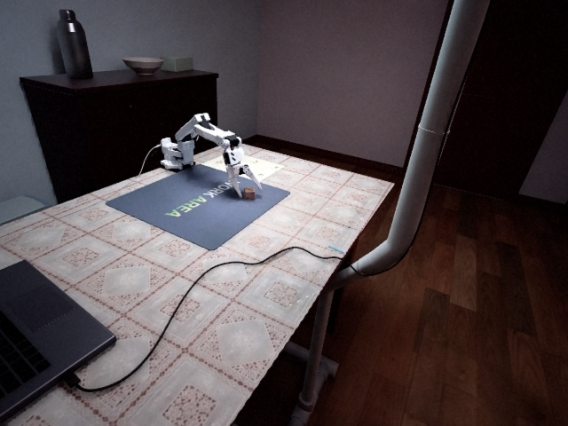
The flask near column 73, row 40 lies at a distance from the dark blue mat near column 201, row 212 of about 4.5 feet.
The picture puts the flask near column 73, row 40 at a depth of 5.3 feet.
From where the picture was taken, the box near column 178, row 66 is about 7.2 feet away.
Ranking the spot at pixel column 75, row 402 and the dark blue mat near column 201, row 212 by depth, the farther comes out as the dark blue mat near column 201, row 212.
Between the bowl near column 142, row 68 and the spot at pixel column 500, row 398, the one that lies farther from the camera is the bowl near column 142, row 68.
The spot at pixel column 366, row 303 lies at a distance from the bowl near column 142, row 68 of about 6.1 feet.
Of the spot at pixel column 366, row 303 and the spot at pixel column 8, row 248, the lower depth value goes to the spot at pixel column 8, row 248.
